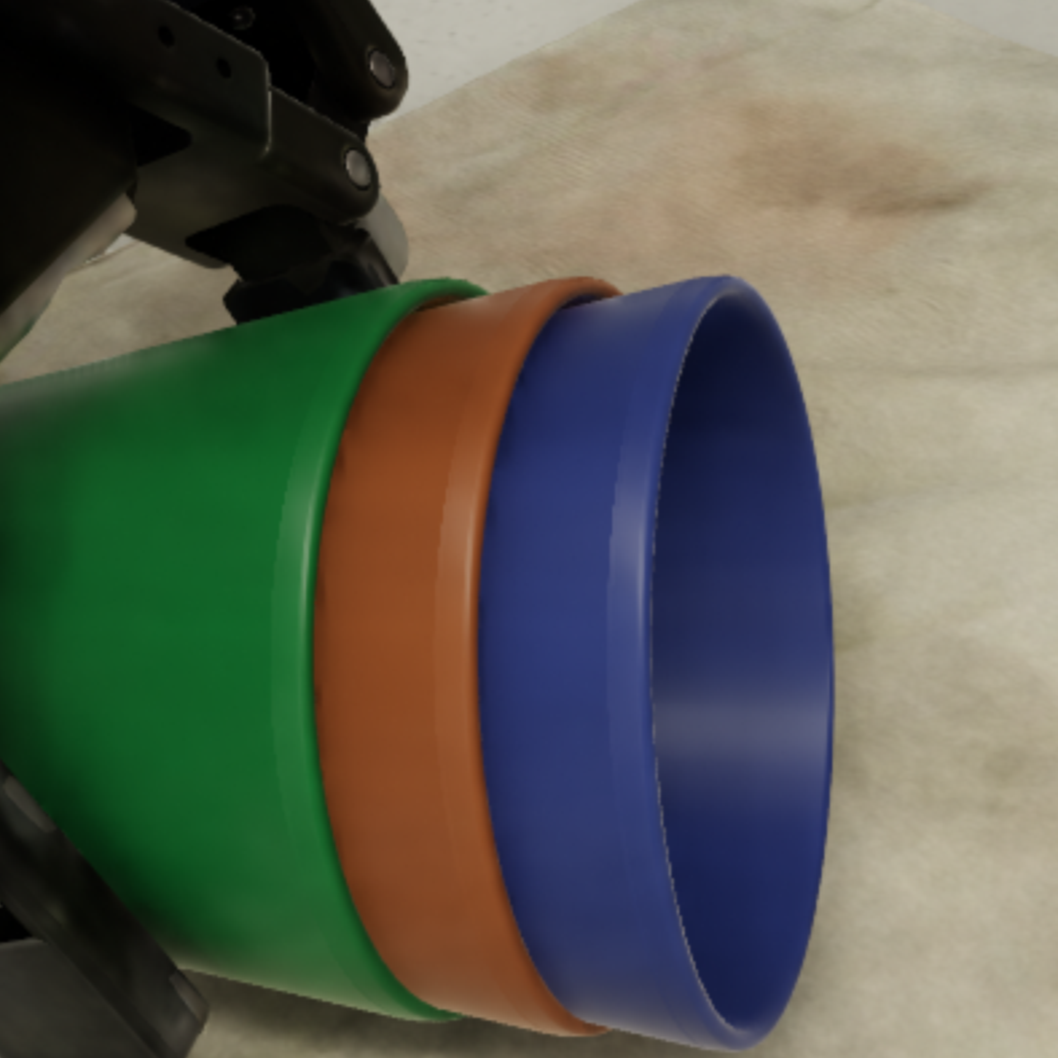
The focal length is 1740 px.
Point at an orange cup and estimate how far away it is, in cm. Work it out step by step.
Pixel: (455, 946)
Edges: (460, 1012), (470, 298)
Span in the image = √((470 − 460)² + (1012 − 298)²) = 714 px
Physical span ≈ 6.7 cm
Depth = focal length × physical span ÷ span in the image = 1740 × 6.7 ÷ 714 = 16.3 cm
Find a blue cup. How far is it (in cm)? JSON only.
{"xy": [707, 839], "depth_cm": 20.6}
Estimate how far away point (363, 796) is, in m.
0.151
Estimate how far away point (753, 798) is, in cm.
20.9
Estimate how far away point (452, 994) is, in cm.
16.2
